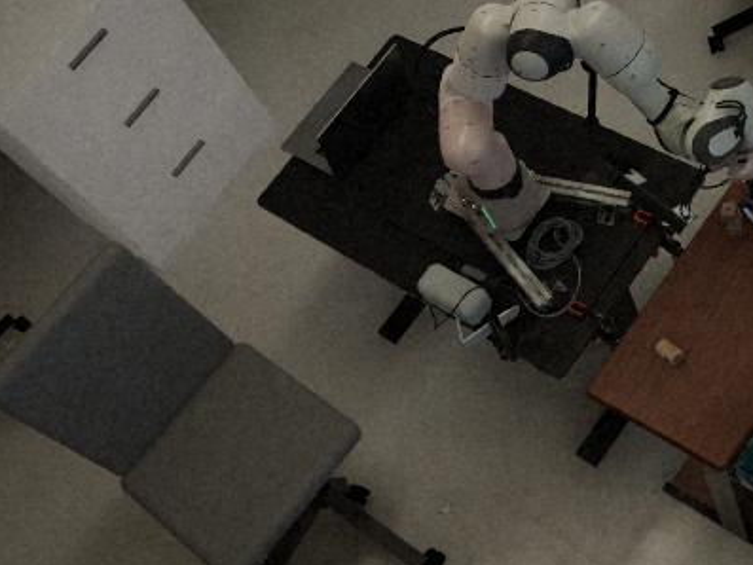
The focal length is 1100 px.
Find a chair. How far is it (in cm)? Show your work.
Pixel: (160, 412)
Opposite edges: (168, 530), (288, 373)
Apparent size = √((288 − 168)² + (530 − 373)²) = 198 px
Real size ≈ 49.4 cm
Depth = focal length × real size / apparent size = 1100 × 49.4 / 198 = 274.4 cm
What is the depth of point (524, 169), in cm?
249.2
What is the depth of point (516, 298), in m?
2.521
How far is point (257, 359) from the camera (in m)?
2.912
